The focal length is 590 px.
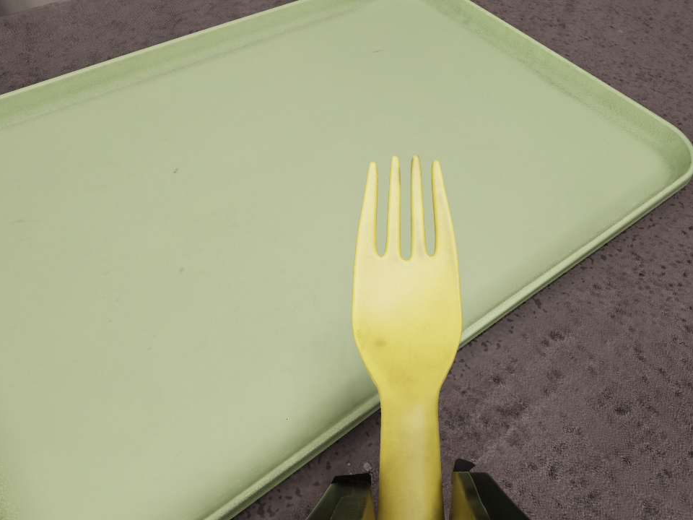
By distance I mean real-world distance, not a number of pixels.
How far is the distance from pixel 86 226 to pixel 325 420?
0.499 feet

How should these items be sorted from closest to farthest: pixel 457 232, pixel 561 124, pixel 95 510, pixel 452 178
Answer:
1. pixel 95 510
2. pixel 457 232
3. pixel 452 178
4. pixel 561 124

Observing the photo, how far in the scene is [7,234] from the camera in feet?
0.95

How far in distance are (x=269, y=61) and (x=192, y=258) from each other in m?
0.16

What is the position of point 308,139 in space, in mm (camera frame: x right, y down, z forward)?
(-21, -68, 336)

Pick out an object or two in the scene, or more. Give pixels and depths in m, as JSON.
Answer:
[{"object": "yellow fork", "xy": [407, 378], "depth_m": 0.123}]

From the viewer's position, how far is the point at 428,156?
328 mm

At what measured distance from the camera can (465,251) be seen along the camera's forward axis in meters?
0.28

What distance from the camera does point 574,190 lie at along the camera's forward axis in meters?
0.31

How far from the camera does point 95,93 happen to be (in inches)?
14.01

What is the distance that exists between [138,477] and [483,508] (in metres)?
0.17

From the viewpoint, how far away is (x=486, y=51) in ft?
1.30

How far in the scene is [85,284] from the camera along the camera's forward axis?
0.887ft

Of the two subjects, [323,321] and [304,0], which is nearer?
[323,321]

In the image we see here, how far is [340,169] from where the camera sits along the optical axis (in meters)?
0.32

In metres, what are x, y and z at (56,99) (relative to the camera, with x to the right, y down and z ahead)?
(-0.162, -0.090, 0.347)

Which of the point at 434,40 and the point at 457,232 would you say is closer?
the point at 457,232

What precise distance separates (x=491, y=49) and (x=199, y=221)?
235 mm
